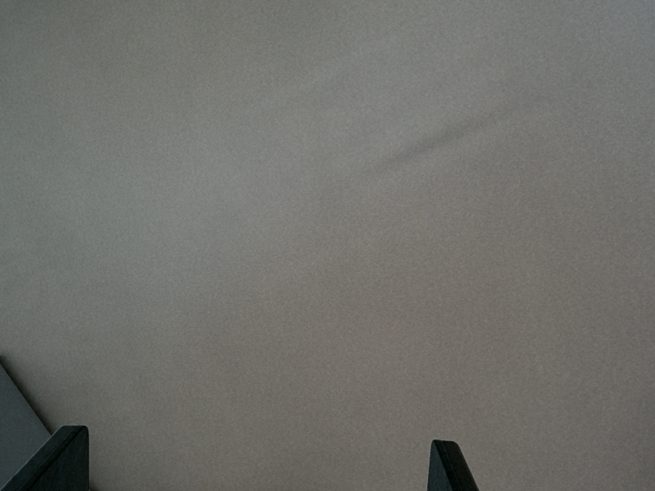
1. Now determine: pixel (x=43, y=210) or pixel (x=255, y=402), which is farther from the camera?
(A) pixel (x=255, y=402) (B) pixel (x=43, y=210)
(B) pixel (x=43, y=210)
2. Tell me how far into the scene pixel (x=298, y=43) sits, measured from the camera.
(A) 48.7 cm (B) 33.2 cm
(A) 48.7 cm
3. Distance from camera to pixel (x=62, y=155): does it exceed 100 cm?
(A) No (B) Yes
(A) No
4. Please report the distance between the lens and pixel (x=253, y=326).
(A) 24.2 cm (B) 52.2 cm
(B) 52.2 cm
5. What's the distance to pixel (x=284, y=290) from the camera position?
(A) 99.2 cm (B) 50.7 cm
(B) 50.7 cm
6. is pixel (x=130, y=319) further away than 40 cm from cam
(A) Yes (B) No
(A) Yes
